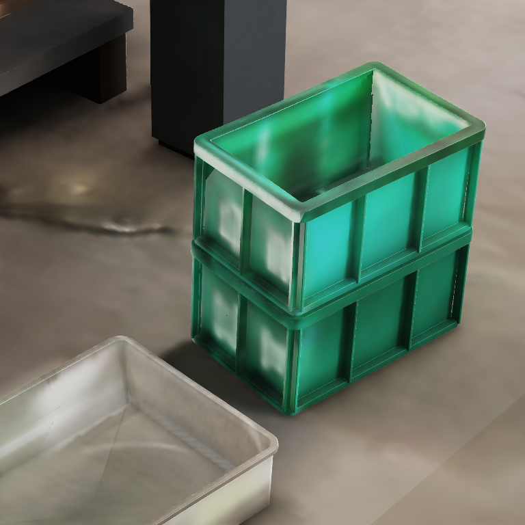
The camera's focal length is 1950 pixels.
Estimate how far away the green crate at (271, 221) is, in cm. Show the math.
Real span ≈ 36.2 cm
Edge pixels: (200, 246), (485, 123)
Span in pixels = √((485 − 200)² + (246 − 123)²) = 310 px
Distance = focal length × real span / span in pixels = 1950 × 36.2 / 310 = 227.7 cm
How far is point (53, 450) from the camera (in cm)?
220.8
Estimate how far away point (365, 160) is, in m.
2.444
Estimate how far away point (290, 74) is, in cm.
295.7
